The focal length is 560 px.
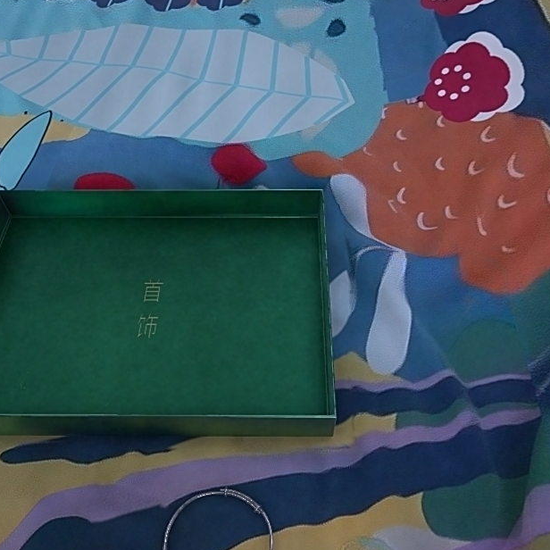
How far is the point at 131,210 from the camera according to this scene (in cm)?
52.0

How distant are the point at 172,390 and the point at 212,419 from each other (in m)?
0.057

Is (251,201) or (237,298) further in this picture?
(251,201)

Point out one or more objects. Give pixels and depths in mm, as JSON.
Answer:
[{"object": "green open box", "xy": [221, 358], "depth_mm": 430}]

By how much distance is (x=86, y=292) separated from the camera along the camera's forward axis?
471 mm

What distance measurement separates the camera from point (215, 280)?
477 millimetres

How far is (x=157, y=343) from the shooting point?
43.9 centimetres

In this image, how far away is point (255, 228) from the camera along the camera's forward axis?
0.514 metres

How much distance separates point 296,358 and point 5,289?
255 millimetres

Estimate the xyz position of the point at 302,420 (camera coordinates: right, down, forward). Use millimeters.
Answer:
(18, 97, 369)

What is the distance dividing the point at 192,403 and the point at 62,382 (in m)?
0.101

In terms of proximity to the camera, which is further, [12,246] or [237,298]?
[12,246]

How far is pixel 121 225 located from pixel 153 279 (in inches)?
2.88

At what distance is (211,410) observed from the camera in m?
0.403

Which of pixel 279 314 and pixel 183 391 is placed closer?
pixel 183 391

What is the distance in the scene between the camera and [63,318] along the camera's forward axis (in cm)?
45.5

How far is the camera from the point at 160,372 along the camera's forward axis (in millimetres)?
423

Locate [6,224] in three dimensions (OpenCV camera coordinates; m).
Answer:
(-0.249, -0.047, 0.520)
